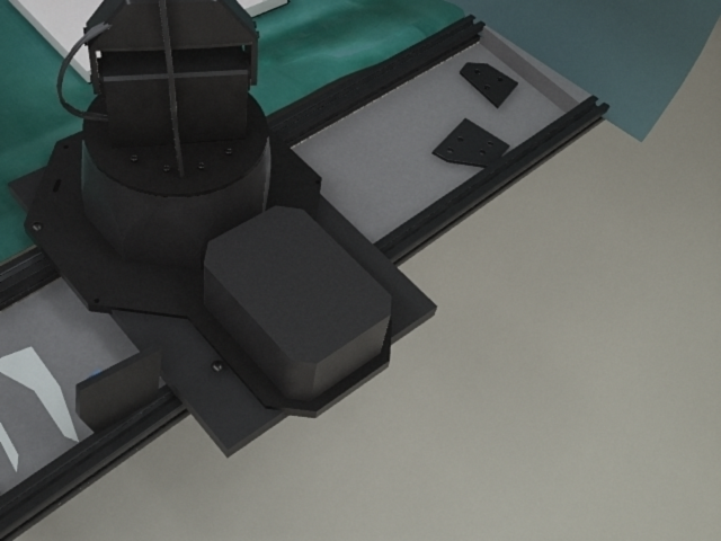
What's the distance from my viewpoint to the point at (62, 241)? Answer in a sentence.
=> The estimated depth of the point at (62, 241) from the camera is 24.6 in.
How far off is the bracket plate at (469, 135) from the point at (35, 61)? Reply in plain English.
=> Straight-line distance, the point at (35, 61) to the bracket plate at (469, 135): 15.0 in.
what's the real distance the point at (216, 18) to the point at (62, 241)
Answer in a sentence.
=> The point at (216, 18) and the point at (62, 241) are 7.9 in apart.
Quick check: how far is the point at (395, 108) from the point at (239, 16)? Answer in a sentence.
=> The Euclidean distance from the point at (395, 108) to the point at (239, 16) measures 11.3 in.
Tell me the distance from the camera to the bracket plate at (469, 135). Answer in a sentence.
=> From the lens, the bracket plate at (469, 135) is about 31.2 in away.
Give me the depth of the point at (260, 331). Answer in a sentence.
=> Seen from the camera, the point at (260, 331) lies at a depth of 21.8 in.
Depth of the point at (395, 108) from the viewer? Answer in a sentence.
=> Relative to the camera, the point at (395, 108) sits at a depth of 31.8 in.
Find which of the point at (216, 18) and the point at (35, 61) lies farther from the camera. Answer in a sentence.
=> Comparing the point at (216, 18) with the point at (35, 61), the object at greater depth is the point at (35, 61).
